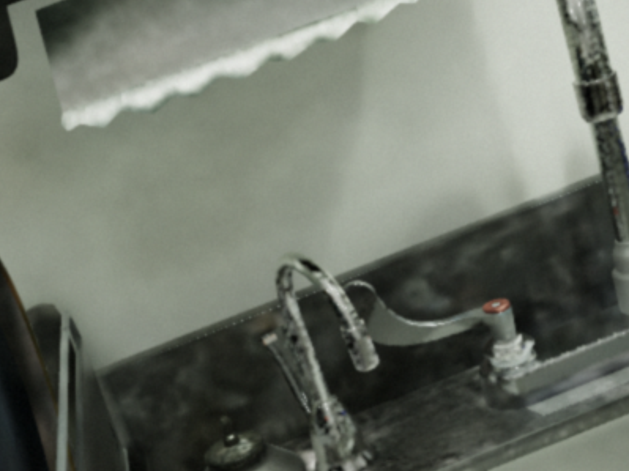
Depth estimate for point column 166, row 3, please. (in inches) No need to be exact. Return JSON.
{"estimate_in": 22}
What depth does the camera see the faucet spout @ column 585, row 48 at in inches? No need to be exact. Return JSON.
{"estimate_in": 23}
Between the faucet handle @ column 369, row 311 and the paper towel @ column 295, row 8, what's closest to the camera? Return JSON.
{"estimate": "paper towel"}
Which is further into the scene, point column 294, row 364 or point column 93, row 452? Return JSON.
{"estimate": "point column 294, row 364"}
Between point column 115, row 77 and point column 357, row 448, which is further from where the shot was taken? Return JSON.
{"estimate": "point column 357, row 448"}
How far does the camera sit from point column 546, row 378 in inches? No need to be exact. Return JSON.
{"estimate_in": 29}
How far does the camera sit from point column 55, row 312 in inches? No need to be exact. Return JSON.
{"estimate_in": 27}
